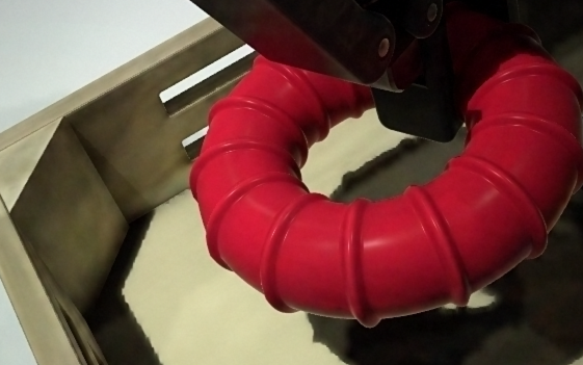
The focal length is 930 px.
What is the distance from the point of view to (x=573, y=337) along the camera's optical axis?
0.776 ft

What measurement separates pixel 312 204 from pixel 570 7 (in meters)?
0.168

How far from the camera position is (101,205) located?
0.293 meters

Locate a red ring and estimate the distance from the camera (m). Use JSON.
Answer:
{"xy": [300, 262], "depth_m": 0.196}

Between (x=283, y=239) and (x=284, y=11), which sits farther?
(x=283, y=239)

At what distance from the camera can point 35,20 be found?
428 mm

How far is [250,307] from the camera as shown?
27.2cm

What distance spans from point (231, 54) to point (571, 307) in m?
0.178

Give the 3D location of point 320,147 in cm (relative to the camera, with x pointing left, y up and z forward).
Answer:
(-1.0, 1.2, 31.1)

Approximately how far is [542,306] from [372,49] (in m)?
0.098

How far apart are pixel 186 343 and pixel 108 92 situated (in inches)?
3.08

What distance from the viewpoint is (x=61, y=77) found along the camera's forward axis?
1.276 feet

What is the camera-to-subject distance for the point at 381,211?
195mm

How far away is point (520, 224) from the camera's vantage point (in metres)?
0.191

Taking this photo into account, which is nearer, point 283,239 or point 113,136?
point 283,239

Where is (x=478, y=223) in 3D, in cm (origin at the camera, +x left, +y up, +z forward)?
(-3.8, -0.8, 18.9)

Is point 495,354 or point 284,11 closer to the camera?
point 284,11

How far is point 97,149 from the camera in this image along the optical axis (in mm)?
287
